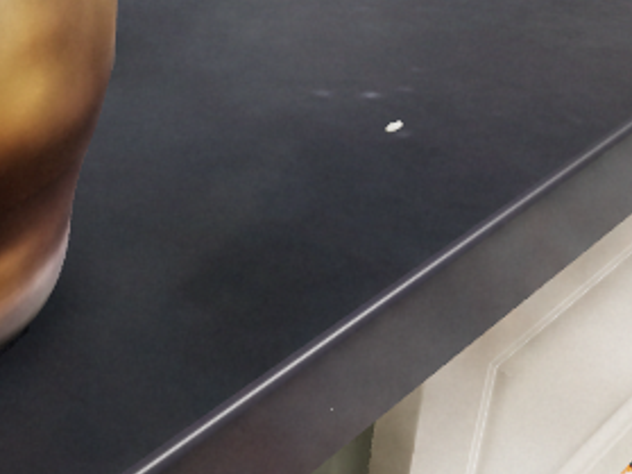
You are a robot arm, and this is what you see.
Q: Give the depth of the surface at [164, 309] relative to the camera. [m] Format: JSON
A: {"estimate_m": 0.281}
Q: Which is the more faraway one, the surface at [87, 44] or the surface at [624, 132]? Format: JSON
A: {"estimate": "surface at [624, 132]"}
Q: Taking 0.26 m as the threshold, is the surface at [549, 10] beyond it from the camera? Format: JSON
A: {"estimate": true}
Q: Between the surface at [87, 44] and the surface at [624, 132], what's the distance in m? Format: JSON
A: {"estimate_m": 0.214}
